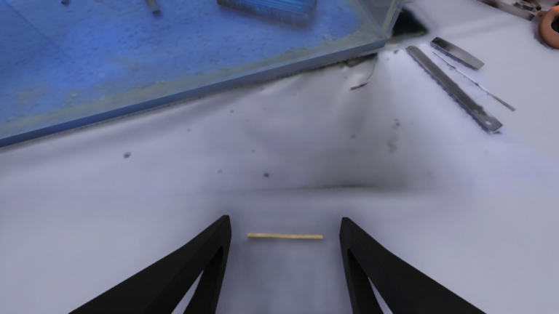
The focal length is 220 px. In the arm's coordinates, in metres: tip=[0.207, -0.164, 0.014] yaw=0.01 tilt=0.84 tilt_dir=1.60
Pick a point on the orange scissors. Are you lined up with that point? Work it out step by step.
Orange scissors: pixel (546, 35)
Where the gripper would land if it went straight down: (285, 226)
Error right in the image ≈ 0.190 m
Error up in the image ≈ 0.139 m
Image right, in the arm's axes = (cos(yaw), sin(yaw)) = (cos(0.01), sin(0.01)) = (1.000, 0.010)
Image up, in the arm's axes = (-sin(yaw), cos(yaw)) = (-0.010, 1.000)
Move = error right · image right + error up · image up = 0.190 · (1.000, 0.010) + 0.139 · (-0.010, 1.000) = (0.189, 0.141) m
Target = tip + move = (0.207, -0.164) + (0.189, 0.141) = (0.396, -0.023) m
Distance to move = √(0.189² + 0.141²) = 0.236 m
Lined up (within 0.02 m)? 0.236 ≥ 0.02, so no
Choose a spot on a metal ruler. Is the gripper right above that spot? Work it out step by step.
Metal ruler: pixel (434, 70)
Where the gripper would land if it went straight down: (285, 226)
Error right in the image ≈ 0.106 m
Error up in the image ≈ 0.111 m
Image right, in the arm's axes = (cos(yaw), sin(yaw)) = (cos(0.01), sin(0.01)) = (1.000, 0.010)
Image up, in the arm's axes = (-sin(yaw), cos(yaw)) = (-0.010, 1.000)
Move = error right · image right + error up · image up = 0.106 · (1.000, 0.010) + 0.111 · (-0.010, 1.000) = (0.105, 0.112) m
Target = tip + move = (0.207, -0.164) + (0.105, 0.112) = (0.312, -0.052) m
Distance to move = √(0.105² + 0.112²) = 0.154 m
Lined up (within 0.02 m)? 0.154 ≥ 0.02, so no
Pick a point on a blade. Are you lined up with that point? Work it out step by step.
Blade: pixel (472, 62)
Where the gripper would land if it went straight down: (285, 226)
Error right in the image ≈ 0.134 m
Error up in the image ≈ 0.118 m
Image right, in the arm's axes = (cos(yaw), sin(yaw)) = (cos(0.01), sin(0.01)) = (1.000, 0.010)
Image up, in the arm's axes = (-sin(yaw), cos(yaw)) = (-0.010, 1.000)
Move = error right · image right + error up · image up = 0.134 · (1.000, 0.010) + 0.118 · (-0.010, 1.000) = (0.133, 0.119) m
Target = tip + move = (0.207, -0.164) + (0.133, 0.119) = (0.340, -0.045) m
Distance to move = √(0.133² + 0.119²) = 0.178 m
Lined up (within 0.02 m)? 0.178 ≥ 0.02, so no
